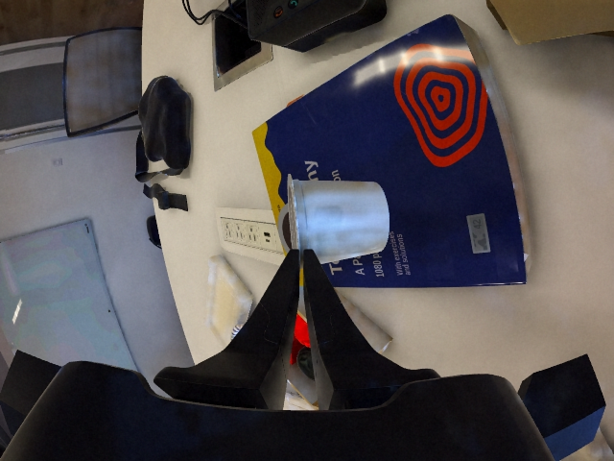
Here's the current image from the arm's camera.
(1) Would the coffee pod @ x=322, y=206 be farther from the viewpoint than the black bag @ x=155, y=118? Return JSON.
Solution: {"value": false}
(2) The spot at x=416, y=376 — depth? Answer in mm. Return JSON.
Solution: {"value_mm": 61}
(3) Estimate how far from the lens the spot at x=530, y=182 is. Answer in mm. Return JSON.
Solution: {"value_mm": 172}
